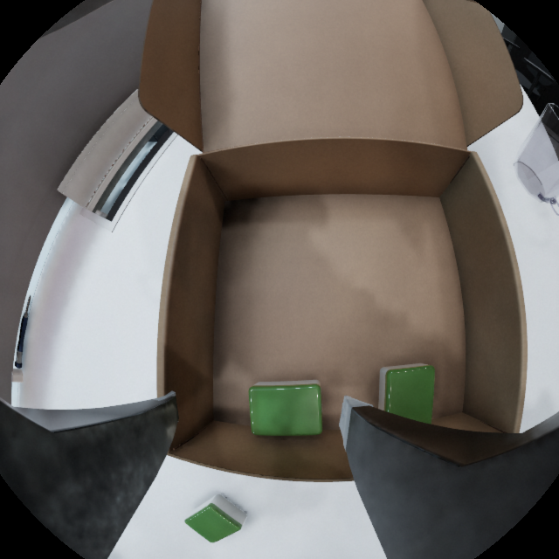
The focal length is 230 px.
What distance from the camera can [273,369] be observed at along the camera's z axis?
15.3 cm

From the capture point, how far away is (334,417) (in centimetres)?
13.8

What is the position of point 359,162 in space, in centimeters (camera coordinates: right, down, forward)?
(5.5, -8.1, 14.1)

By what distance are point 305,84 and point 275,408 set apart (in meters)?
0.203

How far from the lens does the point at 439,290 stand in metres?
0.146

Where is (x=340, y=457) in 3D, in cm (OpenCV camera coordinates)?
(3.2, 9.5, 9.8)

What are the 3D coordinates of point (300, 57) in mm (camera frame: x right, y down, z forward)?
(14, -148, 106)

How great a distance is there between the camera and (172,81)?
0.318 ft

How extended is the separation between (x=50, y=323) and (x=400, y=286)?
1.328ft

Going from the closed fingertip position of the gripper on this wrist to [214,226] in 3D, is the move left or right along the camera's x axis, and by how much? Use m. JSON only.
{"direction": "left", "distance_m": 0.042}

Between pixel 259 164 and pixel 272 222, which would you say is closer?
pixel 259 164

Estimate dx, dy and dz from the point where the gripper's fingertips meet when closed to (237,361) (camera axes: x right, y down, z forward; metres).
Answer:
(-0.022, 0.008, 0.087)

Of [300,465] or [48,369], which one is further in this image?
[48,369]

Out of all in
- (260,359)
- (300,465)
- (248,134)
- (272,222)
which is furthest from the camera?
(272,222)

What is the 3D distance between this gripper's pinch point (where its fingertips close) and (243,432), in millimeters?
82

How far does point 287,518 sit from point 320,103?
12.01 inches

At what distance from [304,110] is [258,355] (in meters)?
0.166

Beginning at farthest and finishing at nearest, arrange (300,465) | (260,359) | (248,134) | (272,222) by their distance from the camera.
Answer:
1. (272,222)
2. (260,359)
3. (248,134)
4. (300,465)

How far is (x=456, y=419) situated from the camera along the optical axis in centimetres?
11.1

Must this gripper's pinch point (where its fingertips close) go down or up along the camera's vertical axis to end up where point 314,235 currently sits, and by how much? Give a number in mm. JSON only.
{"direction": "up", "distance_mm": 82}

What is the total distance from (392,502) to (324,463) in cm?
7.9

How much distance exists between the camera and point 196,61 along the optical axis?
0.360 feet

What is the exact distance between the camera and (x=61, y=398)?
0.176 m

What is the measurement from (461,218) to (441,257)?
0.114ft

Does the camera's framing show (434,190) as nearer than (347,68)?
No

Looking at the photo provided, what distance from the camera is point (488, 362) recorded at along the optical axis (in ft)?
0.336

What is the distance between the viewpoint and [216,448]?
0.106 metres
